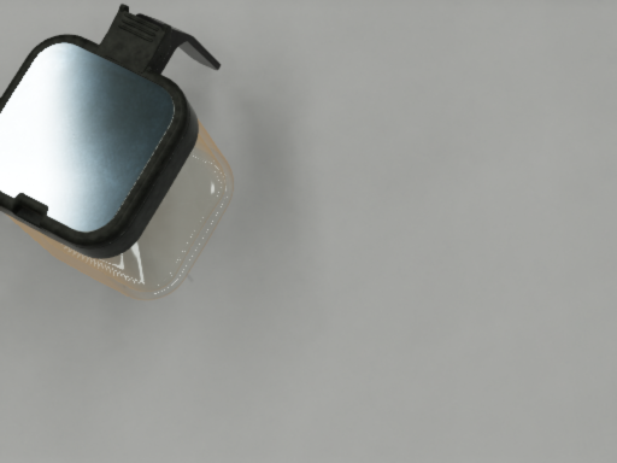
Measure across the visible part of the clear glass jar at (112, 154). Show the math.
Real span ≈ 10.7 cm
Opposite edges: (54, 256), (183, 31)
Span in pixels = sqrt((183 - 54)^2 + (256 - 31)^2) = 259 px
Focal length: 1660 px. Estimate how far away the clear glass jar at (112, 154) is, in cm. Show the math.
Depth = focal length * real span / span in pixels = 1660 * 10.7 / 259 = 68.6 cm
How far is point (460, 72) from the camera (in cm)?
72.0
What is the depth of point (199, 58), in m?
0.713
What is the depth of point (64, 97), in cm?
65.3
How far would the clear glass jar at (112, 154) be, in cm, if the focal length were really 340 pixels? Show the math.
Depth = focal length * real span / span in pixels = 340 * 10.7 / 259 = 14.0 cm
